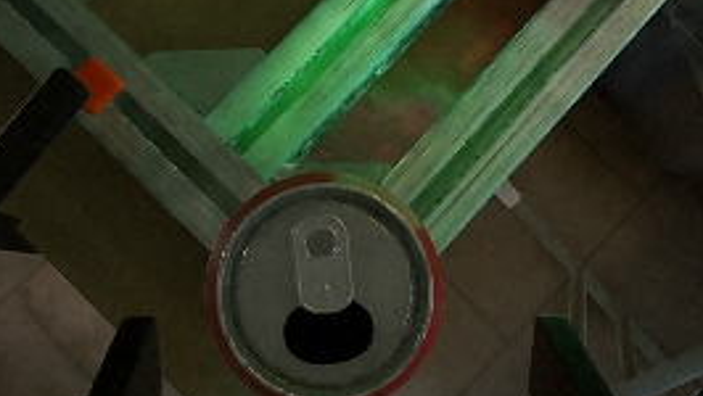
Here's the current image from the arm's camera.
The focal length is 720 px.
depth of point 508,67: 309mm
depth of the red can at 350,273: 179mm
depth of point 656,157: 1142mm
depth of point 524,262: 1150mm
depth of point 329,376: 177mm
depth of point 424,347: 189mm
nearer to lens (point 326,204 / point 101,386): point 101,386
